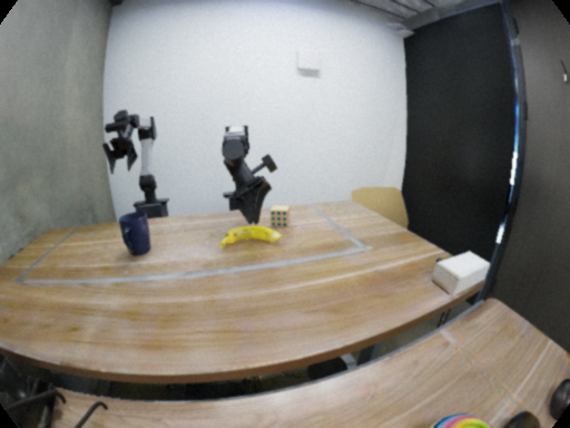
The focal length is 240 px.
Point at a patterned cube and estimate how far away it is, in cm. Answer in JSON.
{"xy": [281, 214], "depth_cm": 74.9}
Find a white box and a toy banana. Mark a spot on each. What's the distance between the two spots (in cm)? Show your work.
White box: at (448, 272), depth ≈ 38.3 cm
Toy banana: at (234, 235), depth ≈ 64.0 cm
Offset in the image plane ≈ 46.9 cm
Depth offset = 64.0 - 38.3 = 25.7 cm
Total distance = √(offset in the image plane² + depth offset²) = √(46.9² + 25.7²) = 53.5 cm
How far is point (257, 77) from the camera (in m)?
1.518
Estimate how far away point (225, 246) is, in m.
0.626
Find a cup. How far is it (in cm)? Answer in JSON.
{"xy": [139, 226], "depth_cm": 53.4}
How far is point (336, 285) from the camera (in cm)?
44.9
